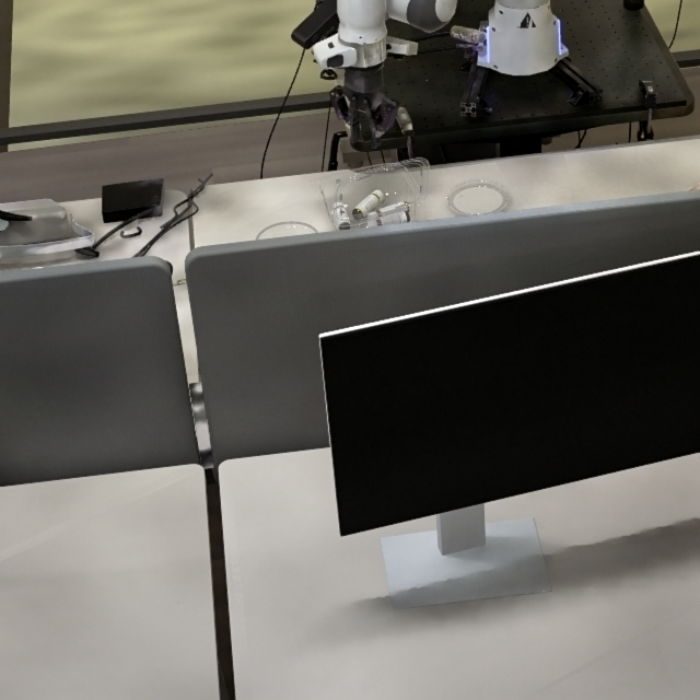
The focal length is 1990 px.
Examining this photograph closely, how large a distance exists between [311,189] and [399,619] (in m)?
1.17

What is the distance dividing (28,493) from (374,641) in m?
0.66

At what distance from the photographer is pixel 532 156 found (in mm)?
3871

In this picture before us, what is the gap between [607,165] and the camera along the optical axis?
3.83 m

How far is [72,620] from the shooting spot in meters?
2.96

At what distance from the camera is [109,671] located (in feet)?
9.42

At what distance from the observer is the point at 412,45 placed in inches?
141.87

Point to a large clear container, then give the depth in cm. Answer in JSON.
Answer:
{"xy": [386, 195], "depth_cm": 357.9}

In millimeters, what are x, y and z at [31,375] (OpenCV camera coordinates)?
(-495, 40, 3082)

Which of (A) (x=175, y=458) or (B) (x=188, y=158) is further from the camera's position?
(B) (x=188, y=158)

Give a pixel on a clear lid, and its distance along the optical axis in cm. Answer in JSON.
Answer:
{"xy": [496, 193], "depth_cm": 377.5}

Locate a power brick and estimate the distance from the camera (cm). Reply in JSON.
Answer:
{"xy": [119, 202], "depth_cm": 379.2}

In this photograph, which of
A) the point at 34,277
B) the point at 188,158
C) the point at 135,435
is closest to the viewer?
the point at 34,277

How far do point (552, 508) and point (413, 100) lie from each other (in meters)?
1.21

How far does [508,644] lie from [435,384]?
0.41 meters

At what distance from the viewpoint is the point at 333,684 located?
2.82 metres

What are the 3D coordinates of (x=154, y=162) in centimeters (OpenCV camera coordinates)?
(-52.2, -50.1, 530.5)

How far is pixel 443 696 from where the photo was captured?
2788 mm

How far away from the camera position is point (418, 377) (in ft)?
8.97
